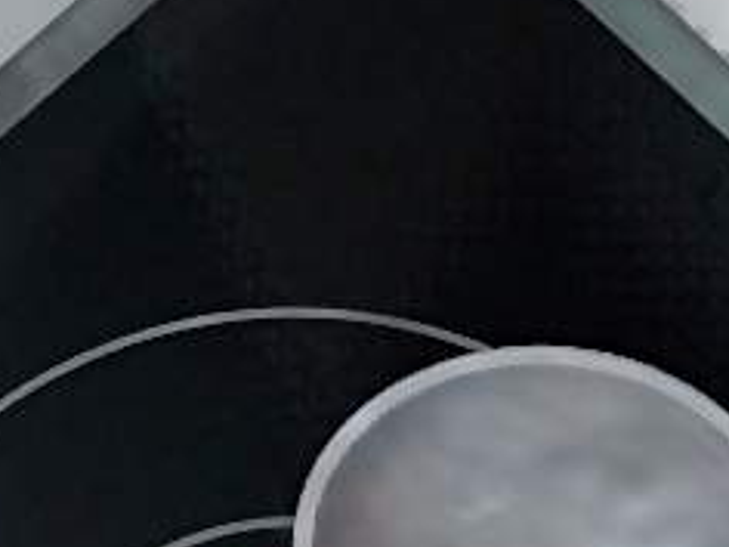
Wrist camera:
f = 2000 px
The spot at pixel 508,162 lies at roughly 22 cm from the camera.
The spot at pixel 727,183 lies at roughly 22 cm from the camera.
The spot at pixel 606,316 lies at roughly 22 cm from the camera.
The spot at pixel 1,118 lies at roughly 23 cm from the camera.
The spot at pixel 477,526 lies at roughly 16 cm from the camera.
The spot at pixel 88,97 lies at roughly 23 cm from the camera.
